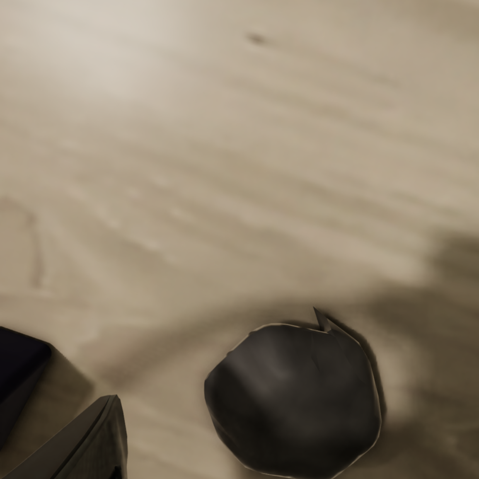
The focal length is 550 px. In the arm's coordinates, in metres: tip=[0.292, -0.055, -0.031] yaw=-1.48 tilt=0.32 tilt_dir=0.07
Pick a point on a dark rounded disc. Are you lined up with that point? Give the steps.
Dark rounded disc: at (316, 383)
Where the gripper would land: (299, 333)
Gap right in the picture ≈ 0.004 m
Gap up in the picture ≈ -0.012 m
Picture right, in the arm's axes = (cos(yaw), sin(yaw)) = (cos(-1.48), sin(-1.48)) = (0.091, -0.996)
Picture up, in the arm's axes = (-sin(yaw), cos(yaw)) = (0.996, 0.091)
Move = gap right × picture right + gap up × picture up = 0.004 × (0.091, -0.996) + (-0.012) × (0.996, 0.091) = (-0.012, -0.005) m
New position = tip + move = (0.292, -0.055) + (-0.012, -0.005) = (0.280, -0.060) m
Distance to move = √((-0.012)² + (-0.005)²) = 0.013 m
Lined up (within 0.02 m)? 0.013 < 0.02, so yes
